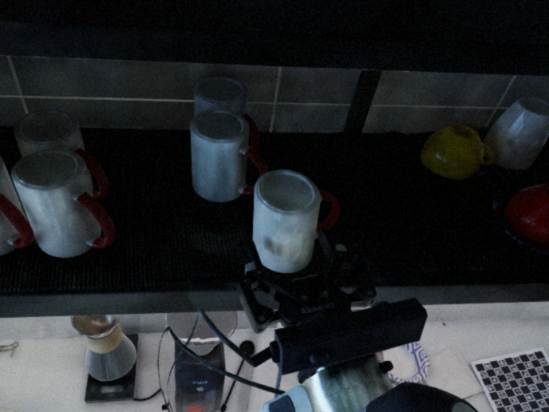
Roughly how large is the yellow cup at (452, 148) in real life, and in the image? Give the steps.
Real size ≈ 9.1 cm
Endpoints: (441, 129), (469, 177)
Size in pixels = √((469 − 441)² + (177 − 129)²) = 56 px
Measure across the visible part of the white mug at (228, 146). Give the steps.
Real size ≈ 12.7 cm
Endpoints: (227, 110), (230, 200)
Size in pixels = √((230 − 227)² + (200 − 110)²) = 90 px
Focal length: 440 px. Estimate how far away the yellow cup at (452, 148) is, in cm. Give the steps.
Distance = focal length × real size ÷ size in pixels = 440 × 9.1 ÷ 56 = 71.5 cm
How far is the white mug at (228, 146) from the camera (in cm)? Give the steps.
Distance = focal length × real size ÷ size in pixels = 440 × 12.7 ÷ 90 = 62.1 cm
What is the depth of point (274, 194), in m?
0.506
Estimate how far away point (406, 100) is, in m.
0.757
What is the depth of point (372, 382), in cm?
39.6
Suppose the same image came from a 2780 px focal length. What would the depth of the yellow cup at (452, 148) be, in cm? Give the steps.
Distance = focal length × real size ÷ size in pixels = 2780 × 9.1 ÷ 56 = 451.8 cm
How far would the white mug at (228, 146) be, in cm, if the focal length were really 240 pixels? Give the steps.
Distance = focal length × real size ÷ size in pixels = 240 × 12.7 ÷ 90 = 33.9 cm
